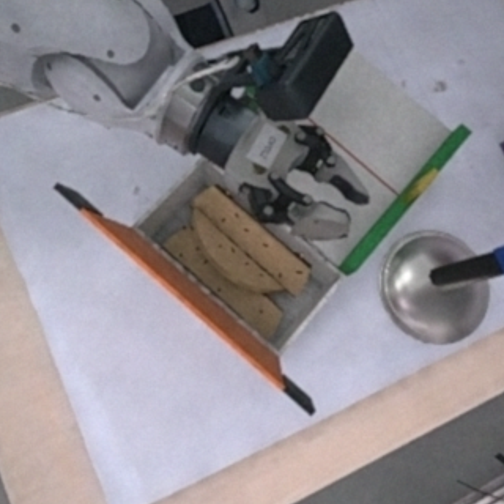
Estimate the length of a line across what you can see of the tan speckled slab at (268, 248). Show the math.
Actual size ≈ 16.1 cm
Edge pixels: (203, 191), (306, 281)
Size in pixels = √((306 - 203)² + (281 - 191)²) = 137 px
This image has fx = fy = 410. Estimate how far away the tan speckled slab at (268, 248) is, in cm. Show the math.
Distance from the camera = focal length · actual size / size in pixels = 410 · 16.1 / 137 = 48.2 cm
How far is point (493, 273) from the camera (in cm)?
33.9
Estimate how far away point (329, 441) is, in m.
0.503
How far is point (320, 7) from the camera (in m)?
1.353
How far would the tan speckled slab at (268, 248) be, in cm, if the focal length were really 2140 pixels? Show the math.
Distance from the camera = focal length · actual size / size in pixels = 2140 · 16.1 / 137 = 251.5 cm
